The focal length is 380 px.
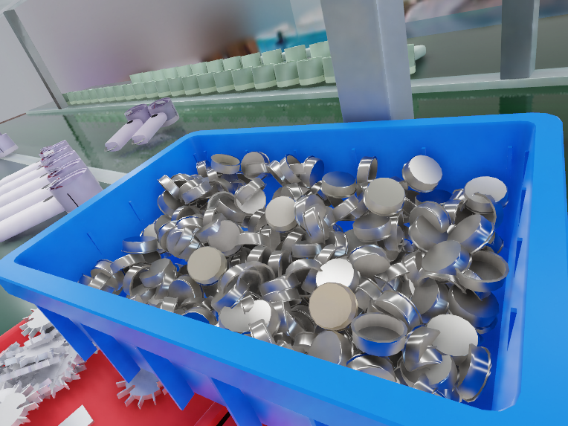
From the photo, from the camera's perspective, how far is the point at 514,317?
136 millimetres

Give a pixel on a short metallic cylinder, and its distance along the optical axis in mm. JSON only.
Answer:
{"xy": [286, 221], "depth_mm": 250}

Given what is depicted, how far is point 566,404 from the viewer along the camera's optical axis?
93mm

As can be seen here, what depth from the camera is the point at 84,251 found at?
0.903 feet

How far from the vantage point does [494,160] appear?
0.235m

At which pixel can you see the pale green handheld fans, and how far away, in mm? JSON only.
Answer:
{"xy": [227, 75], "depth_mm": 1093}

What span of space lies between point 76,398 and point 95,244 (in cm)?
11.7

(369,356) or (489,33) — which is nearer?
(369,356)

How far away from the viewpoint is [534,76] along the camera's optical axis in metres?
0.589

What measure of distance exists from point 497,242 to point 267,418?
0.546 feet

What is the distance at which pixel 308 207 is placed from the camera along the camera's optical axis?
0.784 ft

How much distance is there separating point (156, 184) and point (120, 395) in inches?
6.48

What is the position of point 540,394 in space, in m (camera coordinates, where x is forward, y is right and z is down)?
(0.097, 0.066, 0.046)

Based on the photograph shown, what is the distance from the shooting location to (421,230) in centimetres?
21.4

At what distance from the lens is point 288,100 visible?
2.984 feet

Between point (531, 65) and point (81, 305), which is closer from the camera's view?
point (81, 305)

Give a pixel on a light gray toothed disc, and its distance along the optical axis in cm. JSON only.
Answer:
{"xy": [18, 405], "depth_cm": 24.8}

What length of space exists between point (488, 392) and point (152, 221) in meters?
0.266

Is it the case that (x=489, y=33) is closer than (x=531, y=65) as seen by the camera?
No

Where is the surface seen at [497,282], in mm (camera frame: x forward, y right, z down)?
(178, 100, 33)
